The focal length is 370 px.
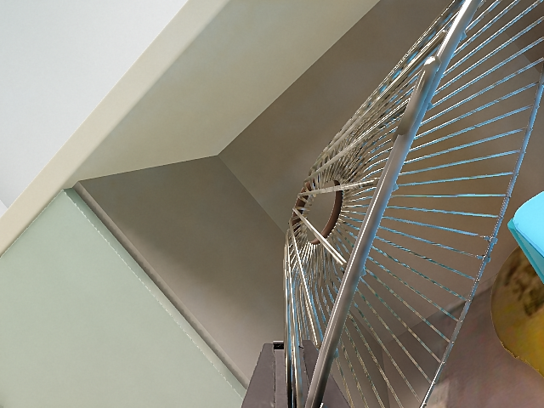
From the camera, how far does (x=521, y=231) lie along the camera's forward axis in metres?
0.269

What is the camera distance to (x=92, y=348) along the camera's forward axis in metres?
0.509

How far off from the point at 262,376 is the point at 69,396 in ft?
1.925

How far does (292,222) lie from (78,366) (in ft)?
1.656

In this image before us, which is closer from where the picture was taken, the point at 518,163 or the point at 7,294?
the point at 518,163

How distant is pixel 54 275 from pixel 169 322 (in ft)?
0.563

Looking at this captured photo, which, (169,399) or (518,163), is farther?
(169,399)

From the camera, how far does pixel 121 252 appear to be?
0.479 metres

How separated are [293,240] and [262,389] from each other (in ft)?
0.152

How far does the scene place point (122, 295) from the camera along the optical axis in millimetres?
483

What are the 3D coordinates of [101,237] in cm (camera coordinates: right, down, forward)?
(-21.7, 4.3, 47.3)

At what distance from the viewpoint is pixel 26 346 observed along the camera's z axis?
0.532 metres

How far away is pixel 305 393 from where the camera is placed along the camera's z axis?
73 millimetres

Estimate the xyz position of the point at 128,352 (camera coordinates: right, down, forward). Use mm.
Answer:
(-192, 199, 498)

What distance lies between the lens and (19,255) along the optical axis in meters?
0.505

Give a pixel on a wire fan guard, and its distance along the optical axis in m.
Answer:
[369, 230], 0.054 m

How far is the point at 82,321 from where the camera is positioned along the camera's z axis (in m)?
0.504
